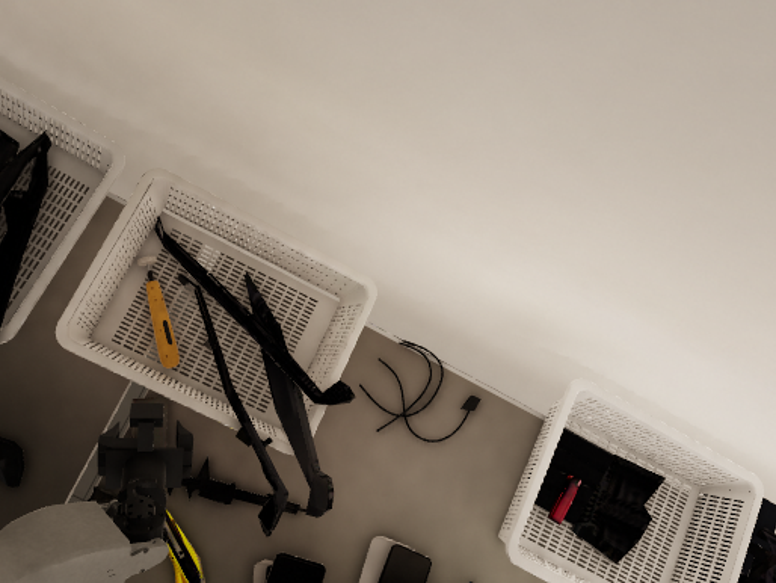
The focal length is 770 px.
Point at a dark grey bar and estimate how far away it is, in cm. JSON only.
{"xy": [293, 404], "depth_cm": 112.7}
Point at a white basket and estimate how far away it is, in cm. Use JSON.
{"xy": [118, 268], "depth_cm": 114.6}
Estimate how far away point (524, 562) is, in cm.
115.4
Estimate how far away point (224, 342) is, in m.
1.210
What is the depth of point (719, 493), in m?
1.339
